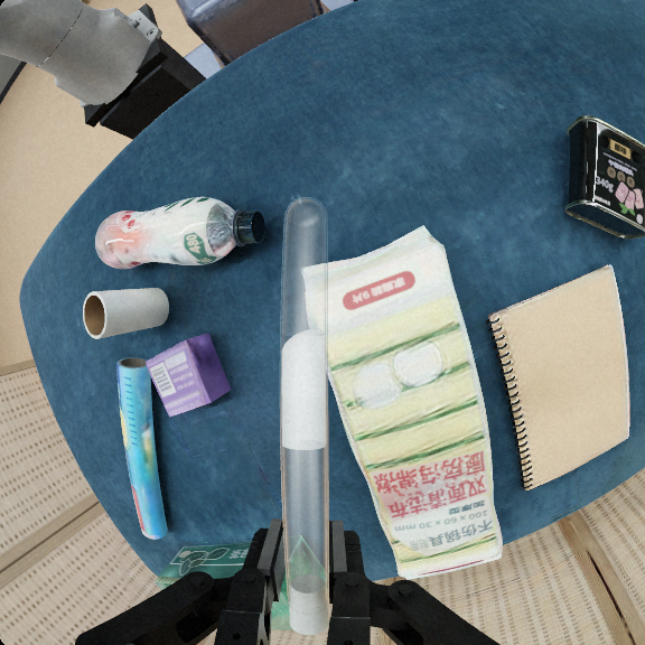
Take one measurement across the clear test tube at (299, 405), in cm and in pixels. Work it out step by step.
Actual span ≈ 1.9 cm
Endpoints: (280, 406), (327, 405)
Apparent span = sqrt((327 - 280)^2 + (406 - 405)^2) = 47 px
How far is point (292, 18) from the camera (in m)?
0.349
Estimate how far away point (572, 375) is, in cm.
24.3
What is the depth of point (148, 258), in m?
0.286
